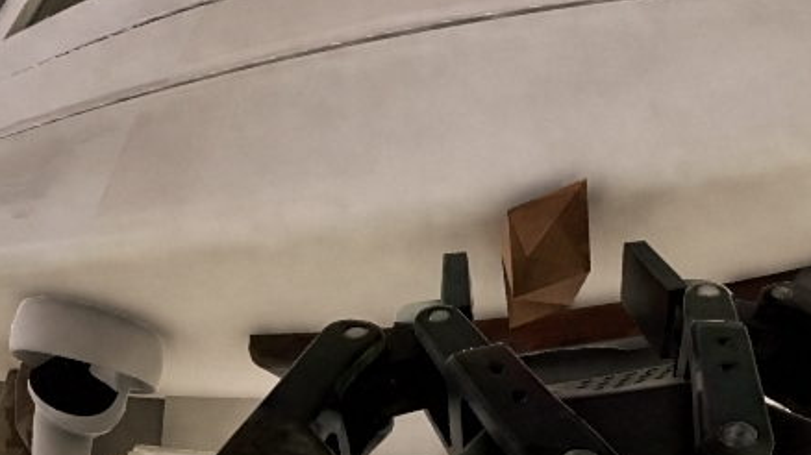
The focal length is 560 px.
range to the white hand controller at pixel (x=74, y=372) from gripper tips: 0.277 m.
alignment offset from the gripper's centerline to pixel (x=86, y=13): Left 0.269 m, then up 0.099 m.
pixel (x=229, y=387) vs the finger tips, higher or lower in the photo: Lower.
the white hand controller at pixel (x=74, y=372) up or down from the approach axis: Down.
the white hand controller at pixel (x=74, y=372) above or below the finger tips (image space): Below.
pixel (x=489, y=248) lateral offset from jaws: Left 0.016 m.
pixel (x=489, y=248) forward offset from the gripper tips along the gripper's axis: 0.022 m.
